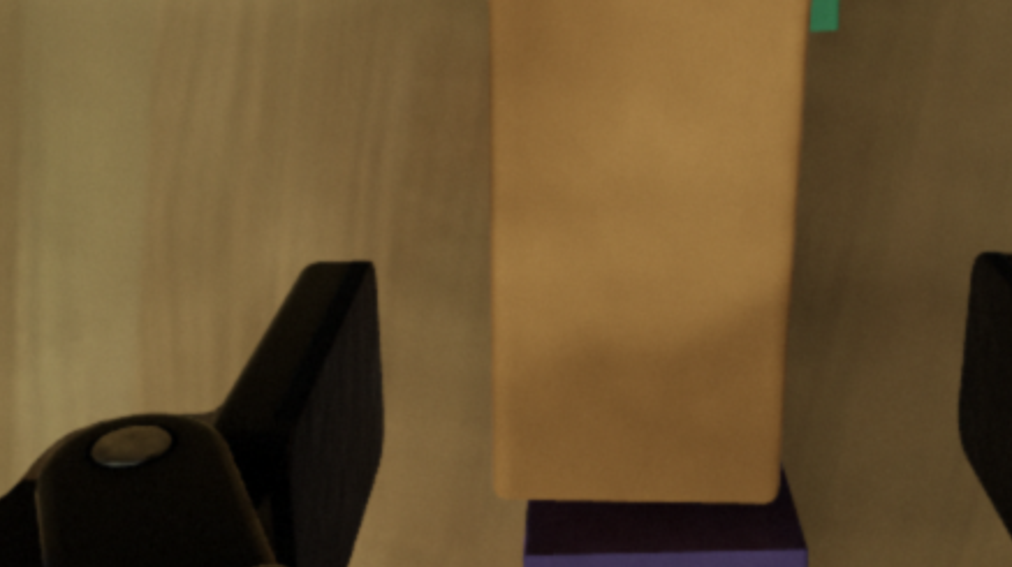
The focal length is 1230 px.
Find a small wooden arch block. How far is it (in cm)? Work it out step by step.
Position in the image: (596, 114)
Opposite edges: (488, 189), (798, 194)
Apparent size = √((798 - 488)² + (194 - 189)²) = 310 px
True size ≈ 3.6 cm
Depth = focal length × true size / apparent size = 1230 × 3.6 / 310 = 14.3 cm
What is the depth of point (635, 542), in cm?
16.0
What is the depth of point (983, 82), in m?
0.26
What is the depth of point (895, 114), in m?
0.26
